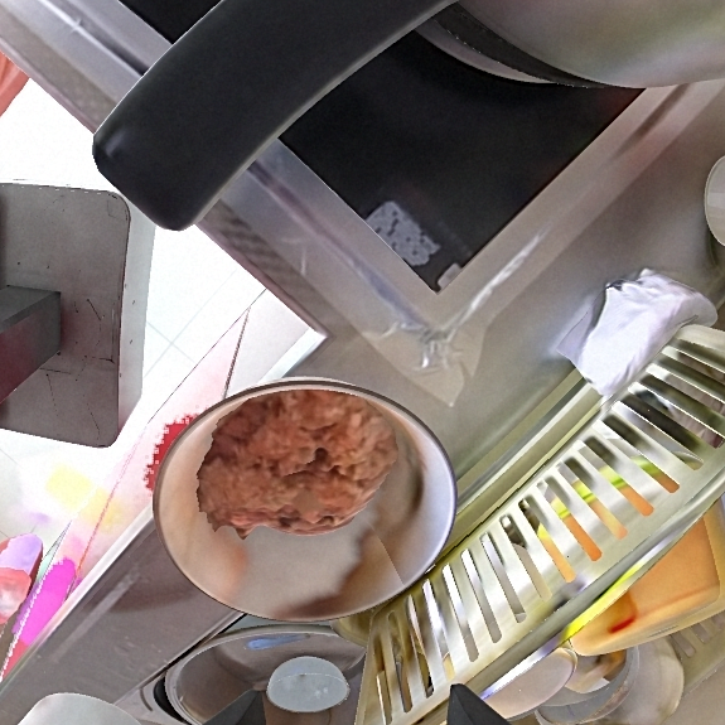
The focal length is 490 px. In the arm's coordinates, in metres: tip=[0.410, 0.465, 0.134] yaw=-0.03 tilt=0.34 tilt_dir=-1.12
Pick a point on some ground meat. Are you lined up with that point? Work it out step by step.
Ground meat: pixel (262, 454)
Going straight down, the gripper lands at: (308, 386)
Gap right in the picture: about -0.032 m
Gap up in the picture: about -0.057 m
Picture right, in the arm's axes = (cos(yaw), sin(yaw)) = (cos(-0.03), sin(-0.03)) = (1.000, -0.030)
Picture up, in the arm's axes = (-sin(yaw), cos(yaw)) = (0.030, 1.000)
Move = gap right * picture right + gap up * picture up = -0.032 * (1.000, -0.030) + (-0.057) * (0.030, 1.000) = (-0.034, -0.056) m
Goal = tip + move = (0.410, 0.465) + (-0.034, -0.056) = (0.376, 0.409) m
Distance to move = sqrt((-0.034)^2 + (-0.056)^2) = 0.066 m
Lined up (within 0.02 m)? 0.066 >= 0.02, so no
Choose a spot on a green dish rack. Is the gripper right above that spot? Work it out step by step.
Green dish rack: pixel (653, 536)
Going straight down, the gripper lands at: (308, 386)
Gap right in the picture: about 0.163 m
Gap up in the picture: about -0.046 m
Picture right, in the arm's axes = (cos(yaw), sin(yaw)) = (cos(-0.03), sin(-0.03)) = (1.000, -0.030)
Picture up, in the arm's axes = (-sin(yaw), cos(yaw)) = (0.030, 1.000)
Move = gap right * picture right + gap up * picture up = 0.163 * (1.000, -0.030) + (-0.046) * (0.030, 1.000) = (0.162, -0.051) m
Goal = tip + move = (0.410, 0.465) + (0.162, -0.051) = (0.572, 0.414) m
Distance to move = sqrt(0.162^2 + (-0.051)^2) = 0.170 m
Lined up (within 0.02 m)? 0.170 >= 0.02, so no
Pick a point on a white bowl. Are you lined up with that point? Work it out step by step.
White bowl: pixel (257, 562)
Going straight down, the gripper lands at: (308, 386)
Gap right in the picture: about -0.048 m
Gap up in the picture: about -0.159 m
Picture right, in the arm's axes = (cos(yaw), sin(yaw)) = (cos(-0.03), sin(-0.03)) = (1.000, -0.030)
Picture up, in the arm's axes = (-sin(yaw), cos(yaw)) = (0.030, 1.000)
Move = gap right * picture right + gap up * picture up = -0.048 * (1.000, -0.030) + (-0.159) * (0.030, 1.000) = (-0.053, -0.158) m
Goal = tip + move = (0.410, 0.465) + (-0.053, -0.158) = (0.357, 0.307) m
Distance to move = sqrt((-0.053)^2 + (-0.158)^2) = 0.167 m
Lined up (within 0.02 m)? 0.167 >= 0.02, so no
